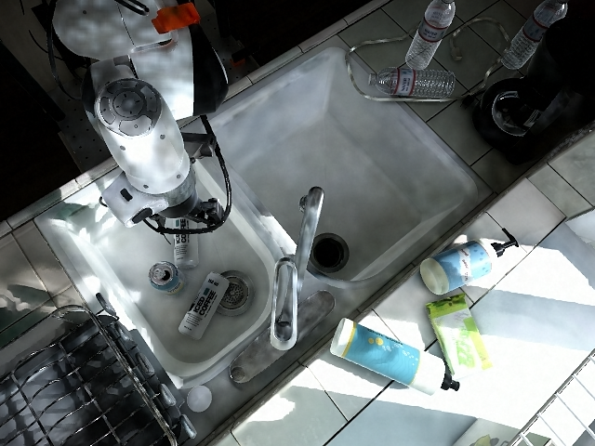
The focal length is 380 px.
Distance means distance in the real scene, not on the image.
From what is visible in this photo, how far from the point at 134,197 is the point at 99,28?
388 mm

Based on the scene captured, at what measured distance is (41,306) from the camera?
29.04 inches

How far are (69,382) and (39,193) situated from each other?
1401 mm

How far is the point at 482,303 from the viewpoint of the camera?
2.278ft

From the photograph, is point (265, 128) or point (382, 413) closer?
point (382, 413)

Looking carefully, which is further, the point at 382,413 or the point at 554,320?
the point at 554,320

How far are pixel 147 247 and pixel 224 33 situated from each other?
0.686 metres

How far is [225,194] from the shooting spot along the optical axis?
2.788 feet

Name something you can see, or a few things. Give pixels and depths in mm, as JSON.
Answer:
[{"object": "soap bottle", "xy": [472, 252], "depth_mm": 658}, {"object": "black coffee maker", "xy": [569, 51], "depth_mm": 678}, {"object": "clear plastic water bottle", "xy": [386, 78], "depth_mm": 889}, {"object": "green packet", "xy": [446, 319], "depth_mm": 666}, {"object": "blue drink can", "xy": [172, 282], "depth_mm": 853}]

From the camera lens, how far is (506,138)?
87.3 centimetres

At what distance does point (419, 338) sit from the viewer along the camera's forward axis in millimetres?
670

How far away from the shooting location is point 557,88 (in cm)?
71.5

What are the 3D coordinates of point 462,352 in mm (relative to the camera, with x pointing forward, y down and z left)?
(648, 221, -282)

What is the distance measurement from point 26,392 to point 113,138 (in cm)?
54.7

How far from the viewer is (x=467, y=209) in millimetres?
853

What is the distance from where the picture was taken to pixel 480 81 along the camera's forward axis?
96.9 centimetres

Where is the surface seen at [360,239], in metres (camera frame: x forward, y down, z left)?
(1.089, 0.047, -0.180)
